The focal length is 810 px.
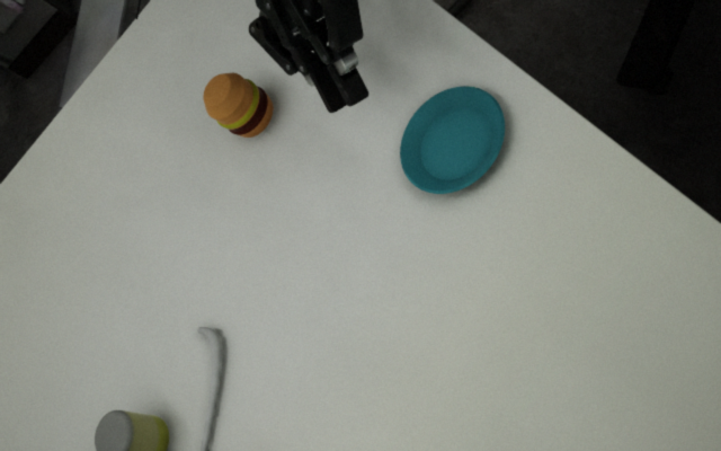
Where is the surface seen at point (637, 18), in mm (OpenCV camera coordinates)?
(524, -392, 1543)

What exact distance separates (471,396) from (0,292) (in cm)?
62.6

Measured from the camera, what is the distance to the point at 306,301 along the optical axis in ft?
2.341

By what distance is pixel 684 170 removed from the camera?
4.590ft

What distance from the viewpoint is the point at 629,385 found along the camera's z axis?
1.787 ft

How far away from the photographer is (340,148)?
2.462ft

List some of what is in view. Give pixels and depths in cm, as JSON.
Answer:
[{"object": "toy burger", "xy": [234, 107], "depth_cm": 77.3}, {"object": "blue dish", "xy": [446, 164], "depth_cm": 67.8}, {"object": "spoon", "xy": [213, 391], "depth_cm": 72.7}]

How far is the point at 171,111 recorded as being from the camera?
0.902 m

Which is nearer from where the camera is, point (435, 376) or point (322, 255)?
point (435, 376)

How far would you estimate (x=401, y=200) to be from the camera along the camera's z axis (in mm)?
694

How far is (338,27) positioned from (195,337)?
32.9cm

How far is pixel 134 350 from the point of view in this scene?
2.657 feet

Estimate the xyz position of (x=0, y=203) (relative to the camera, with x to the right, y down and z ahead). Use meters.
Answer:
(-0.454, -0.028, 1.026)

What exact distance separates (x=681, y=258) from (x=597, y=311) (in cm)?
6.7

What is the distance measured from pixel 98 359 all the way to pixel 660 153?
1030 millimetres

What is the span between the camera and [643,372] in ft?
1.779

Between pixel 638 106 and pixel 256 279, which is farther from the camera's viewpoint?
pixel 638 106
